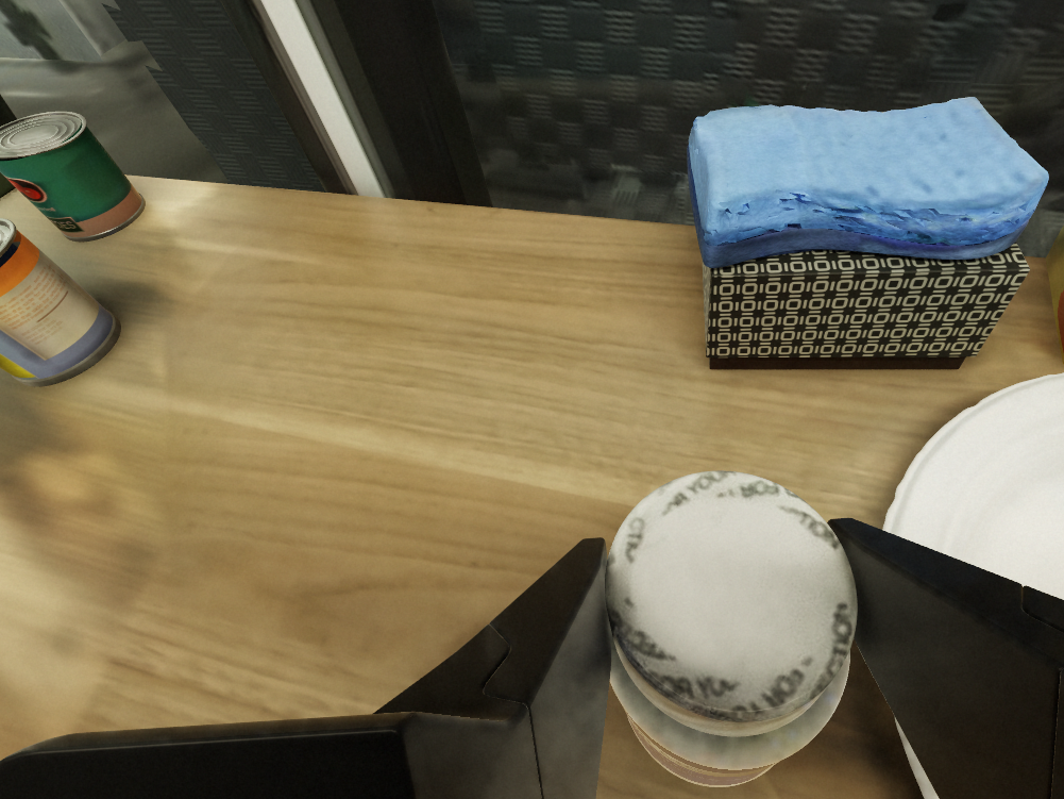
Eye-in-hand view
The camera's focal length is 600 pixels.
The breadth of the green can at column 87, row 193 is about 5.3 centimeters.
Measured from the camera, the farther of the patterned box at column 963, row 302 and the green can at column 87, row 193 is the green can.
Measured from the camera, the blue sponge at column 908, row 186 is 20.1 centimeters away.
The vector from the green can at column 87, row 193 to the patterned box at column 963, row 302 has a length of 47.2 centimeters.
